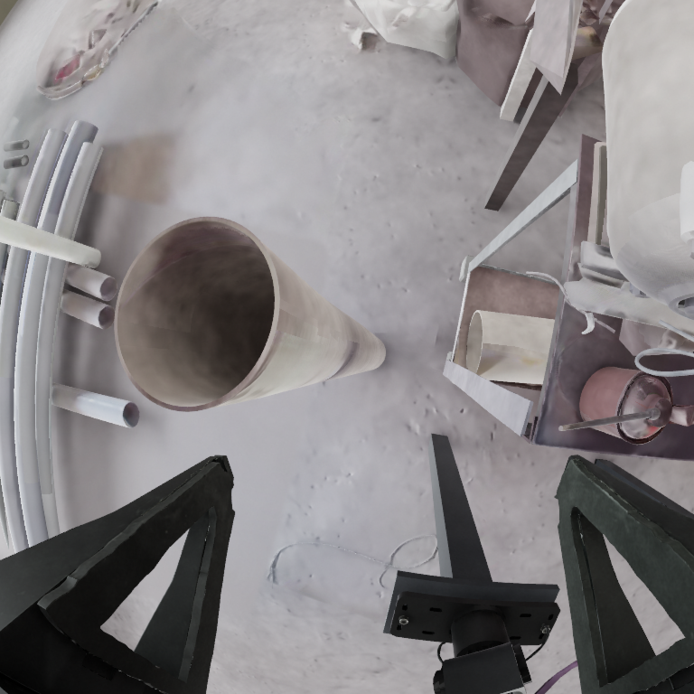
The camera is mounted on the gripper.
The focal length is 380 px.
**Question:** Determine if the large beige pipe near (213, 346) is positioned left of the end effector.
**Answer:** yes

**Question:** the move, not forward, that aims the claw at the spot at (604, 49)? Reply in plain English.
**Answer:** For a straight-on approach to the spot at (604, 49), shift the end effector 130 millimeters to the right and 164 millimeters up.

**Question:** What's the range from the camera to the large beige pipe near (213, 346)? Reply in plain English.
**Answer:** From the viewpoint of this photo, the large beige pipe near (213, 346) is 306 millimeters away.

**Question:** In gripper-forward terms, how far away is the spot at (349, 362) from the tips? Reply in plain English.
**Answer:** Moving straight along its axis, the tool tip reaches the level of the spot at (349, 362) after 354 millimeters.

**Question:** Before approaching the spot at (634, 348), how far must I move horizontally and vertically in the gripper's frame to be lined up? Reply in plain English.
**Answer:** In the gripper's frame, pointing the fingers straight at the spot at (634, 348) calls for a shift of 239 millimeters to the right and 85 millimeters down.

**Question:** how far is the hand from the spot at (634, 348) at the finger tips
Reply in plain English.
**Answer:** The Euclidean distance from the gripper fingertips to the spot at (634, 348) is 342 millimeters.

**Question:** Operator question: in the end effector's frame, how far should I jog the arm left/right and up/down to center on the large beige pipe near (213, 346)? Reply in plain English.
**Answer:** The alignment correction needed for the large beige pipe near (213, 346) in the tool frame is 165 millimeters to the left and 70 millimeters down.

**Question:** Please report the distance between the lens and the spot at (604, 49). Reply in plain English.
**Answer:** The spot at (604, 49) appears at a camera distance of 161 millimeters.

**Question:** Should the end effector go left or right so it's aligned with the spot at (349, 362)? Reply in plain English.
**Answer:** To center on the spot at (349, 362), the arm must translate left.

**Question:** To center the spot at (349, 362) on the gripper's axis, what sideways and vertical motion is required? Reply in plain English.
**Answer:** The alignment correction needed for the spot at (349, 362) in the gripper's frame is 67 millimeters to the left and 175 millimeters down.

